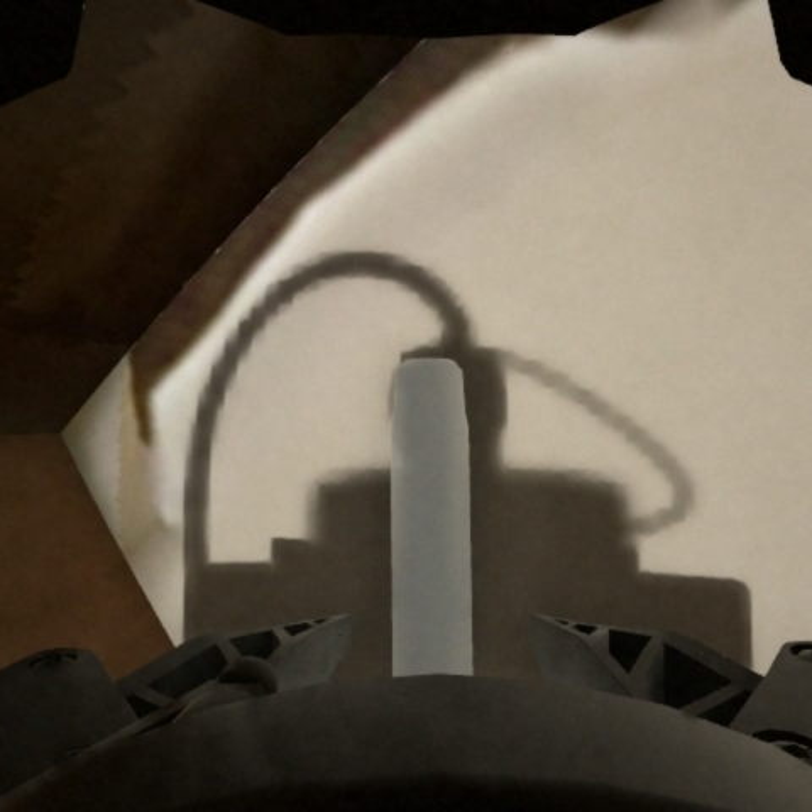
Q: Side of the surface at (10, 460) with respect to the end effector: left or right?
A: Left for the surface at (10, 460).
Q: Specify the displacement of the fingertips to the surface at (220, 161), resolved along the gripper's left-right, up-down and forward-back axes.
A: Go 5.6 centimetres to the left, 11.2 centimetres up and 1.1 centimetres forward.
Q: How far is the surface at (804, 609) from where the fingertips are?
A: 8.8 centimetres away.
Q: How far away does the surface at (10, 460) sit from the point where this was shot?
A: Looks like 13.8 centimetres.
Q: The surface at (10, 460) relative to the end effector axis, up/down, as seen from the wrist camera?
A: Looks like 3.6 centimetres up.
